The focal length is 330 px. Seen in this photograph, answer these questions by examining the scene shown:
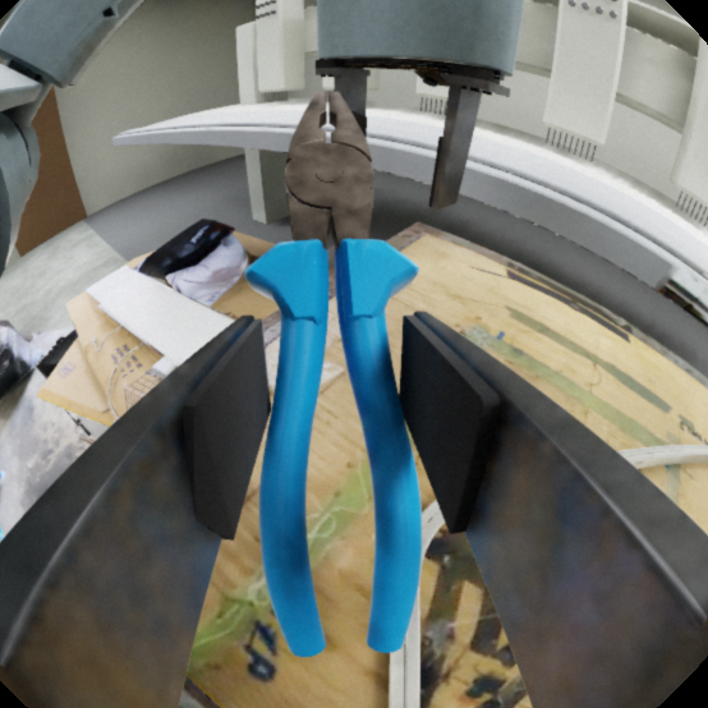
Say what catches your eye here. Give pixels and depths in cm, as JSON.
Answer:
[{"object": "long white panel", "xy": [125, 302], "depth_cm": 58.9}, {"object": "blue handled pliers", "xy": [364, 276], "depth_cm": 9.1}, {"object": "large flat cardboard sheet", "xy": [99, 320], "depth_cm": 58.1}]

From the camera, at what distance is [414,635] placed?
96 millimetres

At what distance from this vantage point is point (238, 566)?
0.398 feet

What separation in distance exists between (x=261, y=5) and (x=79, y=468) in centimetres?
185.6

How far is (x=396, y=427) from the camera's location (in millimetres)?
87

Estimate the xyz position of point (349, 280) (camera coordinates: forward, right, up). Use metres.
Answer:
(0.091, -0.001, 0.021)

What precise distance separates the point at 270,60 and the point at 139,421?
1779 mm

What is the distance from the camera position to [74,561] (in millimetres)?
15

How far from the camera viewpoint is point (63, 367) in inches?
19.68

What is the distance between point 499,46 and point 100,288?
0.89m

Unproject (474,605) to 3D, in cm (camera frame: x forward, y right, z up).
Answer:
(11.2, 5.6, -11.4)

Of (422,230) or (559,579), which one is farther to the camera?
(422,230)

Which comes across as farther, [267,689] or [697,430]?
[697,430]

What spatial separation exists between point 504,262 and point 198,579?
35.6cm

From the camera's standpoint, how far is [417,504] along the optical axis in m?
0.09

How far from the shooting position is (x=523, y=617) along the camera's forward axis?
29mm

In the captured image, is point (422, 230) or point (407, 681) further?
point (422, 230)

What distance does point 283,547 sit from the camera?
7.9 cm
